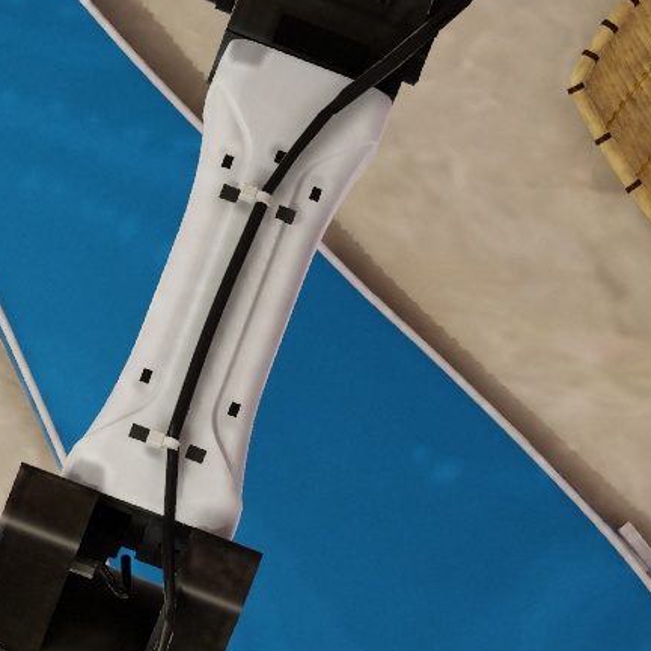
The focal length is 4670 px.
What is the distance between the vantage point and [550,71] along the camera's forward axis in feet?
6.84

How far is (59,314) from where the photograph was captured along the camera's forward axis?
2026mm

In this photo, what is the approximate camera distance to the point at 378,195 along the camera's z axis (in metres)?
2.07

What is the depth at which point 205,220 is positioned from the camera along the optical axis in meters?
1.66

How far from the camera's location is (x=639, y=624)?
203.2 centimetres

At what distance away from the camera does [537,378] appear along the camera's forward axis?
6.788ft

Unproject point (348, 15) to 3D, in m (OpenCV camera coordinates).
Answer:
(0.008, -0.111, 1.684)

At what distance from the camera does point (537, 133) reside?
2.08m

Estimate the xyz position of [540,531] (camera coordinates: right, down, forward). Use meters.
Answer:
(0.094, 0.090, 2.037)

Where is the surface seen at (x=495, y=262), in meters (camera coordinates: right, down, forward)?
(0.075, -0.028, 2.073)

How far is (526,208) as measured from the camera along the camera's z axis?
2077mm

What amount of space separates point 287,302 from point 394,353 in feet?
1.30

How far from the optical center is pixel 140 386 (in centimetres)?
163.4

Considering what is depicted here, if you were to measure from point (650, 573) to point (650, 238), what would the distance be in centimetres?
15.2

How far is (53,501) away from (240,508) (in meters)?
0.07

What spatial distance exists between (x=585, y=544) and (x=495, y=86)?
0.21 m
